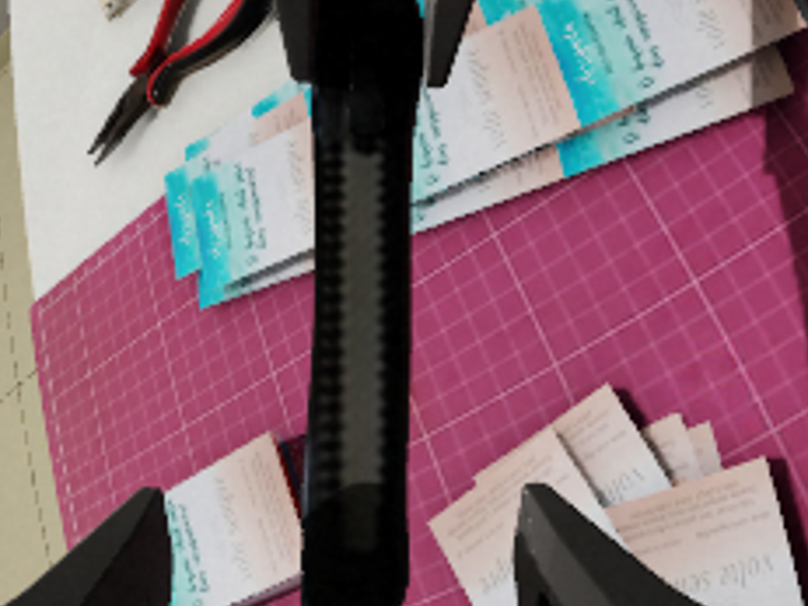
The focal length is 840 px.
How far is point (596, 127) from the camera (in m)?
0.255
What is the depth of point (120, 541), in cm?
8.6
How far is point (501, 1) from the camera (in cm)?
28.6
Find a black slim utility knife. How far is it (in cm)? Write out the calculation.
Pixel: (358, 85)
Opposite edges: (314, 275), (412, 277)
Apparent span = √((412 - 314)² + (277 - 275)²) = 98 px
True span ≈ 1.5 cm
Distance = focal length × true span / apparent span = 840 × 1.5 / 98 = 12.9 cm
